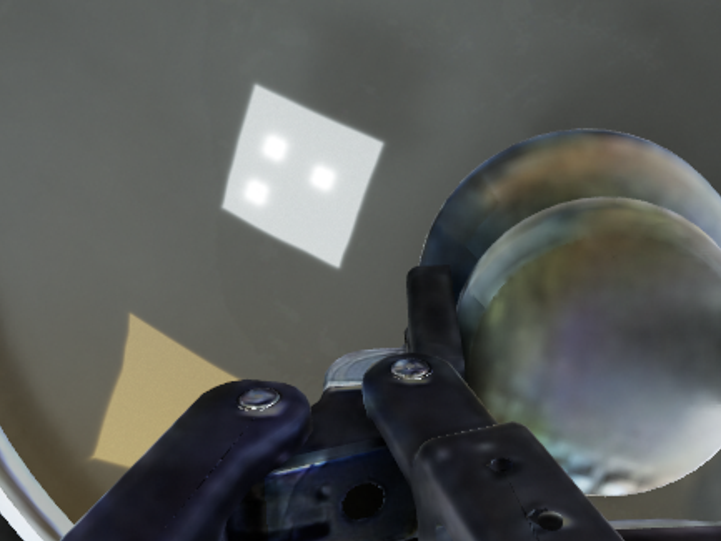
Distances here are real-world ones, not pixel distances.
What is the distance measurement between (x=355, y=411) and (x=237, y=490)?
0.024 meters

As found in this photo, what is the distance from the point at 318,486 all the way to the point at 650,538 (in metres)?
0.041

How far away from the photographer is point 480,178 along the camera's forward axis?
16.3 cm

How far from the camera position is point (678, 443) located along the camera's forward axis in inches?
5.88

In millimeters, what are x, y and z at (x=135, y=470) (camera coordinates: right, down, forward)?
(-23, 21, 103)

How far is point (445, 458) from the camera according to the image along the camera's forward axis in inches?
3.65

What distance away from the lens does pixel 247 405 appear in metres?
0.113

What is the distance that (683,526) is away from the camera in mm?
92

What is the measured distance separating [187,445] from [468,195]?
0.075 m

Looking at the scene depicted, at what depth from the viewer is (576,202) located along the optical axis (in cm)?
14.5

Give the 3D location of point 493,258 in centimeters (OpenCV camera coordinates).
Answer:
(2.0, -0.2, 14.4)

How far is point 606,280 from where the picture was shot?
140 mm

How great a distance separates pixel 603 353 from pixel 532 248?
0.065 ft

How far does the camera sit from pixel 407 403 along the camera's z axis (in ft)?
0.364

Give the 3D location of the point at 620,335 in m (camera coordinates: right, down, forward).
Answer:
(0.039, 0.010, 0.142)

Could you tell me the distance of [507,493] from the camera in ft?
0.283
